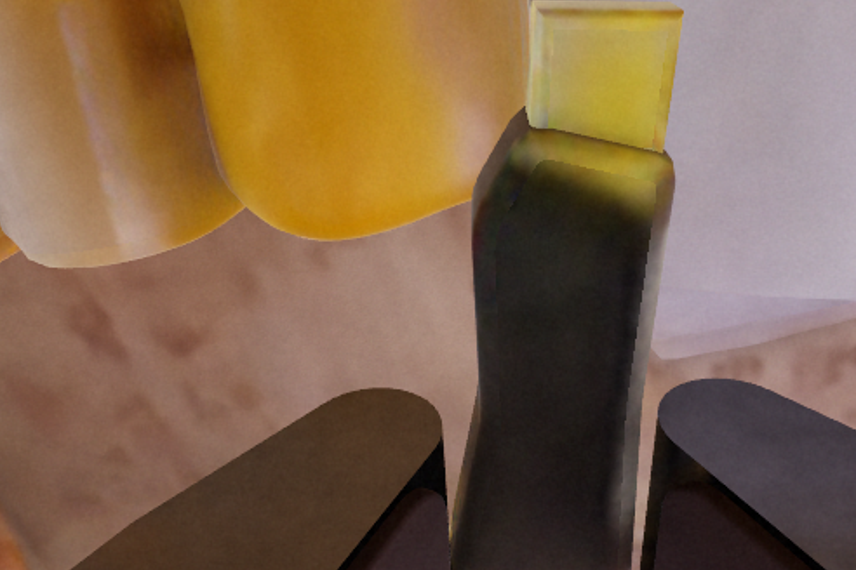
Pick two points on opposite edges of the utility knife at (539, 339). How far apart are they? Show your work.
True size ≈ 2.4 cm
Edge pixels: (477, 336), (650, 347)
Size in the image = √((650 - 477)² + (347 - 336)²) = 173 px
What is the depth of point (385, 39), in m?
0.199
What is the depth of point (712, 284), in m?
0.239
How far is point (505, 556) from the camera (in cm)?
12.4
